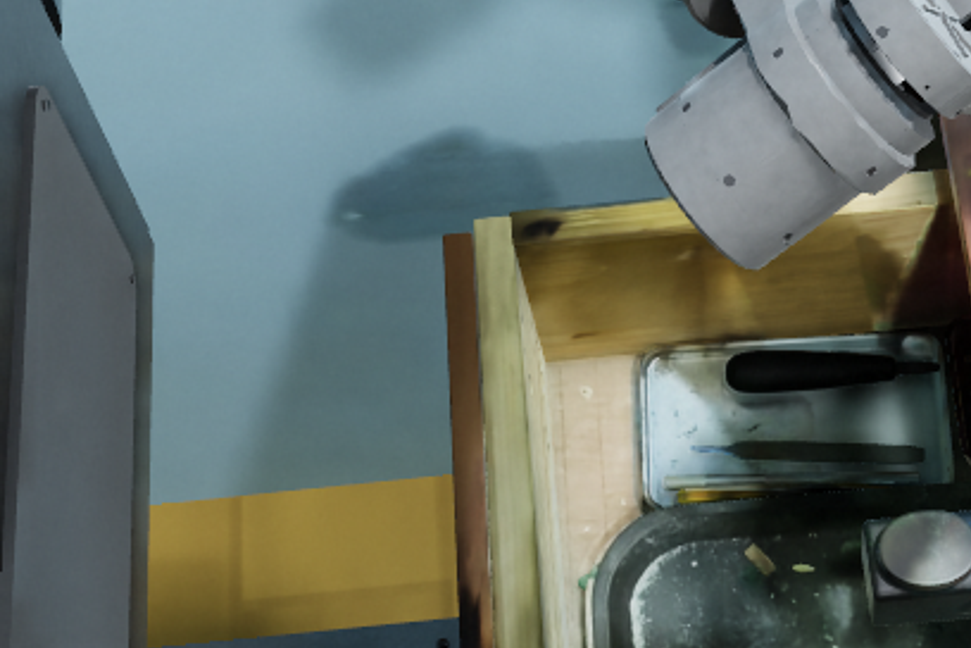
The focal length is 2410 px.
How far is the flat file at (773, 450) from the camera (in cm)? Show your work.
Physical size: about 14.2 cm
Opposite edges: (690, 448), (925, 455)
Apparent size = sqrt((925 - 690)^2 + (455 - 448)^2) = 235 px
Depth = focal length * physical size / apparent size = 2410 * 14.2 / 235 = 145.6 cm
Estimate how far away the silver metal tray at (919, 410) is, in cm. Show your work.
Physical size: about 18.8 cm
Opposite edges: (640, 429), (947, 401)
Apparent size = sqrt((947 - 640)^2 + (429 - 401)^2) = 308 px
Depth = focal length * physical size / apparent size = 2410 * 18.8 / 308 = 147.1 cm
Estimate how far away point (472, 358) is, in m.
1.341
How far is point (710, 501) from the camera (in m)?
1.451
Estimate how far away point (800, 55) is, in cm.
80.5
